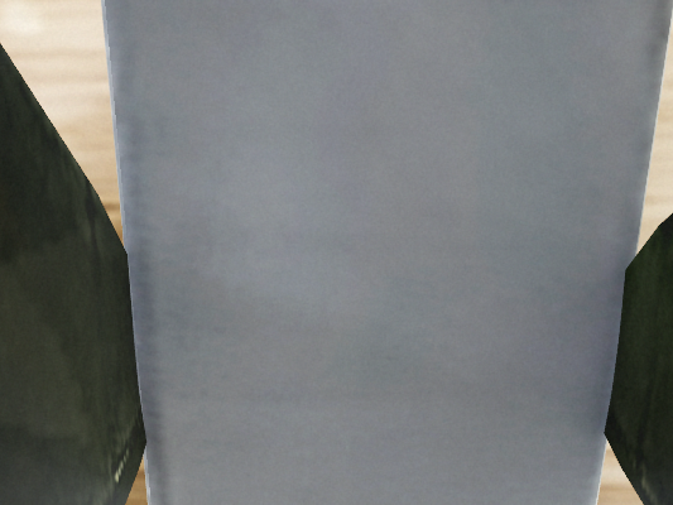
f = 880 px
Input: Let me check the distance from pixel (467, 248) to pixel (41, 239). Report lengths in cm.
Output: 4.3 cm
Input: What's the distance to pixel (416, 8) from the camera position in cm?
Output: 7.8 cm
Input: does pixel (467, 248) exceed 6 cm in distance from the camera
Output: yes
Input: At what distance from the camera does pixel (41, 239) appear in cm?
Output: 6.2 cm
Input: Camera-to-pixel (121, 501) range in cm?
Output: 8.4 cm
